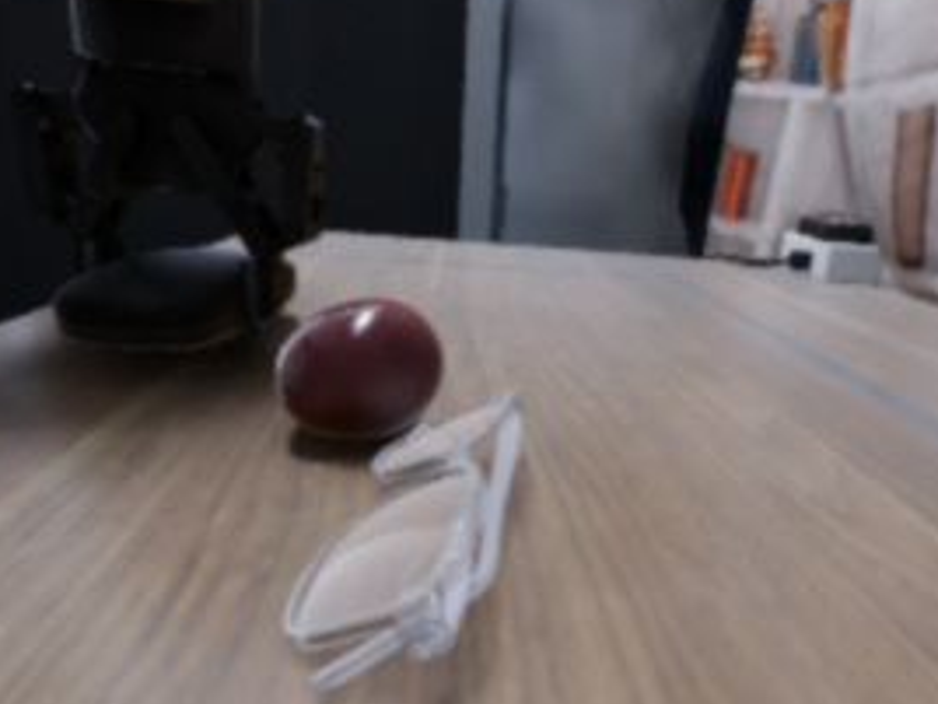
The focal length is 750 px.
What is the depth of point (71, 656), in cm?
15.3
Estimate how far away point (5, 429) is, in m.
0.261
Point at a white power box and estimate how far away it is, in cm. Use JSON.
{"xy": [848, 253], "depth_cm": 87.0}
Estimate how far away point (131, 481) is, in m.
0.231
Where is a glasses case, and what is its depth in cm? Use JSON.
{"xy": [113, 313], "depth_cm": 31.1}
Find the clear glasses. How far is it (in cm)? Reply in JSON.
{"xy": [386, 555], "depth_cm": 16.6}
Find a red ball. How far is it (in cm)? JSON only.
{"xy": [330, 380], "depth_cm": 25.2}
